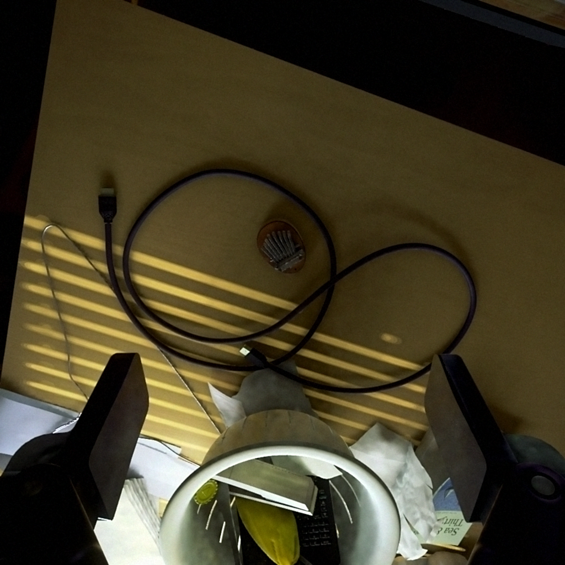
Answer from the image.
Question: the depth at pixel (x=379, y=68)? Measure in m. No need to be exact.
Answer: Approximately 1.05 m.

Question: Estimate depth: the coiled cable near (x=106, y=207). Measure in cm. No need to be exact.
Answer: Approximately 51 cm.

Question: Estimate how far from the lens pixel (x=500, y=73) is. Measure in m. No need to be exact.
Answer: Approximately 1.16 m.

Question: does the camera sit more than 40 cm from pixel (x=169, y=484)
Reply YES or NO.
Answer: YES.

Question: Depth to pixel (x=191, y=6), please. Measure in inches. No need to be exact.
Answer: Approximately 40 in.

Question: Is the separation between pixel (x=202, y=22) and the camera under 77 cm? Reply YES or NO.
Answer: NO.

